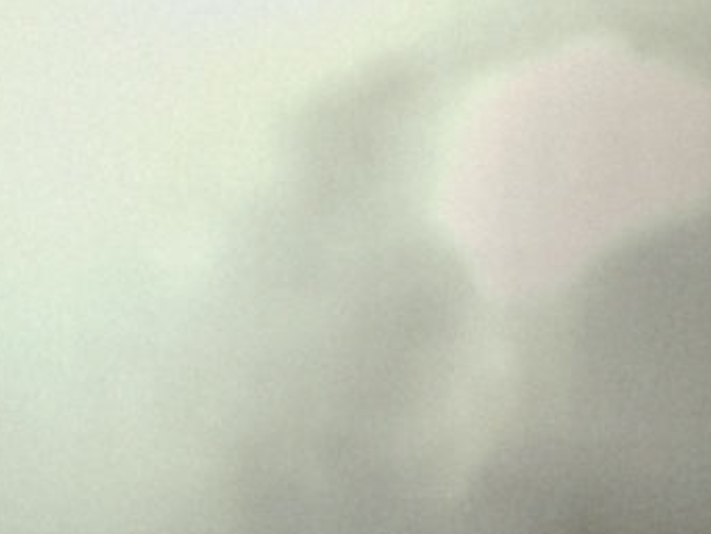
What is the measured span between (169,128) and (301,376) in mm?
12

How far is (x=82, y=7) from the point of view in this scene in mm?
64

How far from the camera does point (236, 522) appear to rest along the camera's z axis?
57mm

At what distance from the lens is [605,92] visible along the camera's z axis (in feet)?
0.203

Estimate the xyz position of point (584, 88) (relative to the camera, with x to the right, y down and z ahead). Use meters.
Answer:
(0.009, -0.007, 0.062)

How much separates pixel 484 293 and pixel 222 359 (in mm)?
10

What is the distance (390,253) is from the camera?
0.060 m

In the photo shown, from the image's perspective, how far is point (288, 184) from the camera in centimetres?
6.1

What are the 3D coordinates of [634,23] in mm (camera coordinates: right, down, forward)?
(12, -10, 63)

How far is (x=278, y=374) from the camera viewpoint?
59 millimetres

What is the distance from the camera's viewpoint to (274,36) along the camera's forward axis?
0.207ft

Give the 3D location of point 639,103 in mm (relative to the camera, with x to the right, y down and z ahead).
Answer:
(12, -7, 62)

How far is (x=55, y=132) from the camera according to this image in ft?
0.205

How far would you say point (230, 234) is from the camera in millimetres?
61
